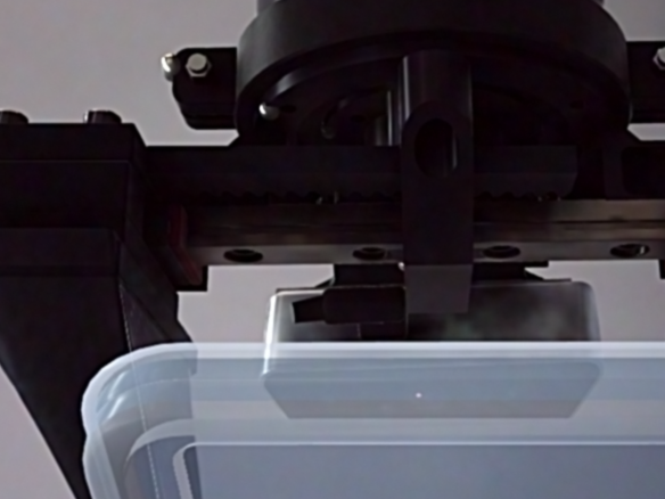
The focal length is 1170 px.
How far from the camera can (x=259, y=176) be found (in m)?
0.171

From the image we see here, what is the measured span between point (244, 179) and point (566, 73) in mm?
49

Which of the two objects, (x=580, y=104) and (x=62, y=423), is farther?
(x=580, y=104)

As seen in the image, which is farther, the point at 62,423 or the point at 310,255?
the point at 310,255

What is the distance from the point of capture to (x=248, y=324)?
1.007 meters

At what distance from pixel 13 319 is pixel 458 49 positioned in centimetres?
7.0

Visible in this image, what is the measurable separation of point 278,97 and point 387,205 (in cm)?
2.3

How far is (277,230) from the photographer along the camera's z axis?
18.0cm

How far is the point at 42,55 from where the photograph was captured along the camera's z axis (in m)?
1.401

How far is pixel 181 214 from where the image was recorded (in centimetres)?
17.7

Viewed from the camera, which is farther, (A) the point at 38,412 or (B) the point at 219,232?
(B) the point at 219,232

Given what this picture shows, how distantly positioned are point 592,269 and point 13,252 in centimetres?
98.1

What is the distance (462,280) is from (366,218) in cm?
1.8

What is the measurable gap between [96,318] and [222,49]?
0.052m

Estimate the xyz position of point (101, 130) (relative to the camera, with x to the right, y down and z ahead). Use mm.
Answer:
(-32, -16, 165)

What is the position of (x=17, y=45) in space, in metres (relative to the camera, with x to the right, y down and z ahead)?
(-0.369, -0.240, 1.420)

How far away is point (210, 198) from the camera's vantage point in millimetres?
187

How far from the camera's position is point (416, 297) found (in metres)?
0.184

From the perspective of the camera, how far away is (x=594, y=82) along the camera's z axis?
173 millimetres

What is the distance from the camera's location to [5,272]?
0.508ft

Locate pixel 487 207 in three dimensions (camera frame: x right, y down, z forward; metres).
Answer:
(0.024, -0.006, 0.179)
